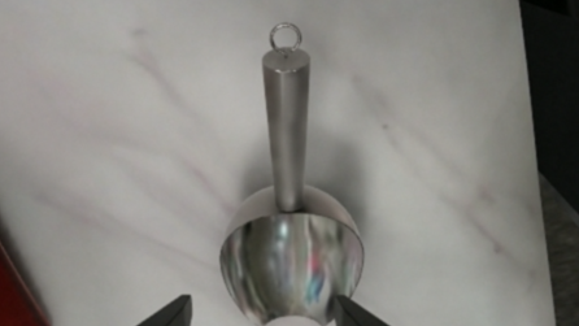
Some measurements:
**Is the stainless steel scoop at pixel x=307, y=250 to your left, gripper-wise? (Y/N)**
N

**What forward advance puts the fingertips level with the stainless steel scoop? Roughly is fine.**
roughly 13 cm

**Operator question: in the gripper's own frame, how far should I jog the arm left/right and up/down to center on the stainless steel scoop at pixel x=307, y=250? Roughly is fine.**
right 4 cm, down 6 cm

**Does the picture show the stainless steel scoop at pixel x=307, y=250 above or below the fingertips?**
above

